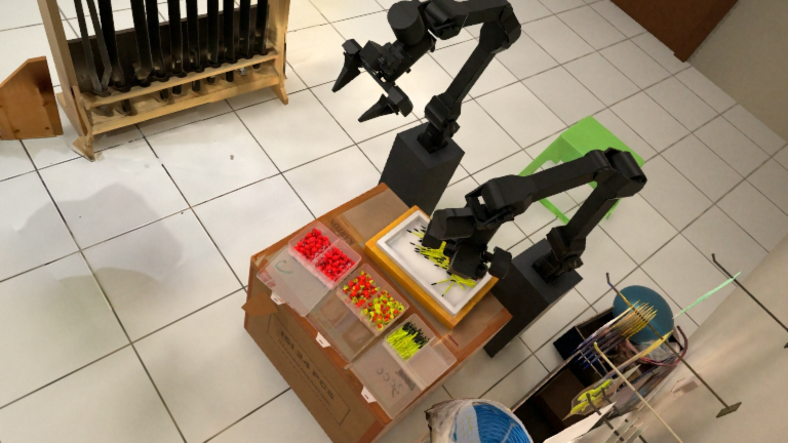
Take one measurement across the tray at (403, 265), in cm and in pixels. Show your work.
Real size ~ 26.7 cm
Edge pixels: (387, 225), (474, 305)
Size in pixels = sqrt((474 - 387)**2 + (305 - 225)**2) = 118 px
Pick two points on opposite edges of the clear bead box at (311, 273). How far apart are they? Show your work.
Real size ~ 13.6 cm
Edge pixels: (285, 245), (328, 291)
Size in pixels = sqrt((328 - 285)**2 + (291 - 245)**2) = 63 px
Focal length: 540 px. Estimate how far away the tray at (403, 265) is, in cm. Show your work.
Distance from the camera = focal length * real size / size in pixels = 540 * 26.7 / 118 = 122.2 cm
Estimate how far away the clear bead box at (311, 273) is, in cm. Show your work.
Distance from the camera = focal length * real size / size in pixels = 540 * 13.6 / 63 = 116.6 cm
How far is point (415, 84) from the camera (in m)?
2.170
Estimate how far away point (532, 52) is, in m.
2.531
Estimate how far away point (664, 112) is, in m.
2.536
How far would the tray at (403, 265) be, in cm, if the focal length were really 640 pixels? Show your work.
Distance from the camera = focal length * real size / size in pixels = 640 * 26.7 / 118 = 144.8 cm
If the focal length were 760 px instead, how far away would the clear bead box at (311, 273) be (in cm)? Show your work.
Distance from the camera = focal length * real size / size in pixels = 760 * 13.6 / 63 = 164.1 cm
